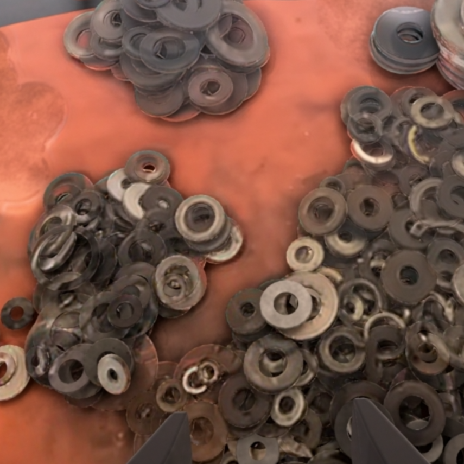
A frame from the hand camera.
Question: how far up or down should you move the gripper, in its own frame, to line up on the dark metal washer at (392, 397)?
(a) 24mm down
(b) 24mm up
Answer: (a)

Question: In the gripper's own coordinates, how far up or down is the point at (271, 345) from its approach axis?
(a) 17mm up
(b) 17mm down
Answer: (b)

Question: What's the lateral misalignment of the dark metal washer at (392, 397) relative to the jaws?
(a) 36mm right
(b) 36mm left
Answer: (a)

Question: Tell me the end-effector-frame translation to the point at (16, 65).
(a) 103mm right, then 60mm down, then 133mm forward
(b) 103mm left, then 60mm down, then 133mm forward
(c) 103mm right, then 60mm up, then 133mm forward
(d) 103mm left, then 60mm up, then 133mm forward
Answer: (d)

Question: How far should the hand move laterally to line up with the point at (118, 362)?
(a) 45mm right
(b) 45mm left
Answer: (b)

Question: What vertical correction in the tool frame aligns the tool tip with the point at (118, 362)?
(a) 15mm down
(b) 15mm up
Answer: (a)

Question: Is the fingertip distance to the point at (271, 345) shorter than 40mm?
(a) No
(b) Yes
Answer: (a)

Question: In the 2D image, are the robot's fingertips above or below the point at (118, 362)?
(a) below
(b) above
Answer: (a)

